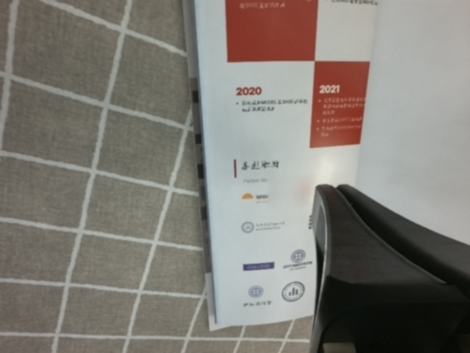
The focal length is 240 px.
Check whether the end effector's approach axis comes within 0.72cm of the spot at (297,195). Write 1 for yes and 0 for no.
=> 0
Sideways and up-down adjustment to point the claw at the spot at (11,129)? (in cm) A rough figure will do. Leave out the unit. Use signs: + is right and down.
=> (-16, -3)
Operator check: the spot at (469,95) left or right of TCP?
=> right
